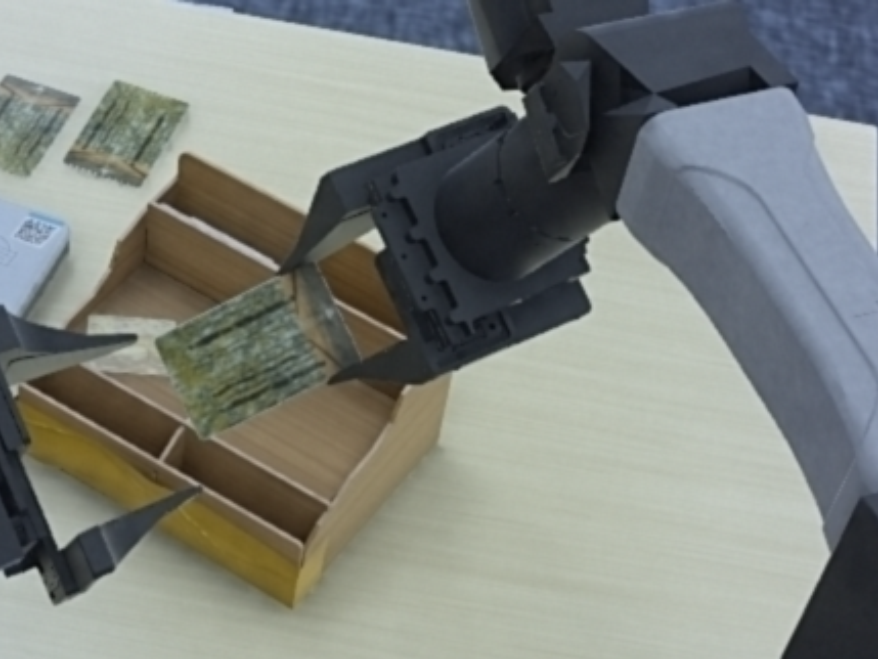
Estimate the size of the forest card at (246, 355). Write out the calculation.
True size ≈ 8.6 cm
Edges: (176, 391), (339, 310)
Apparent size = √((339 − 176)² + (391 − 310)²) = 182 px
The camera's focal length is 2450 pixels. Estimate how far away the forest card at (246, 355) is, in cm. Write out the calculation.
Depth = focal length × true size ÷ apparent size = 2450 × 8.6 ÷ 182 = 115.8 cm
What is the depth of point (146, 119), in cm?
157.5
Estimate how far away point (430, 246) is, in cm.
106.3
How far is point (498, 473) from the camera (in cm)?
141.5
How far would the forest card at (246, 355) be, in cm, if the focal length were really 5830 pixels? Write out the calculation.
Depth = focal length × true size ÷ apparent size = 5830 × 8.6 ÷ 182 = 275.5 cm
